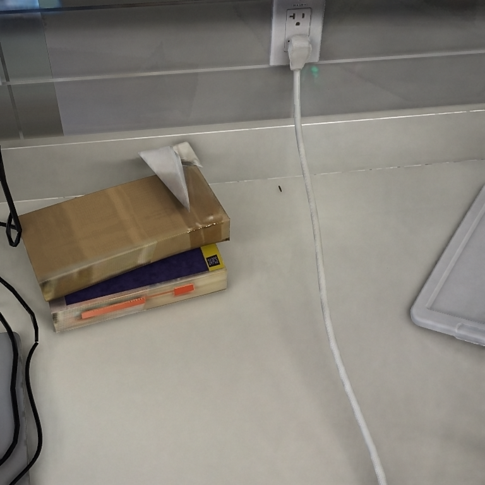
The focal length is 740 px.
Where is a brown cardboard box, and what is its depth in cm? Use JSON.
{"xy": [132, 227], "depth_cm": 100.3}
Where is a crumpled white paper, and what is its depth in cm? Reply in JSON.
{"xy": [167, 156], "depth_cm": 101.0}
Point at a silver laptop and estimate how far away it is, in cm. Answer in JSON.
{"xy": [12, 467], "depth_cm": 85.7}
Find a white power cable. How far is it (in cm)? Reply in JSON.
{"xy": [297, 59], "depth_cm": 101.7}
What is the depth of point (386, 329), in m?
1.022
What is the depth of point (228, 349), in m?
0.991
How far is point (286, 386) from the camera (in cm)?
95.8
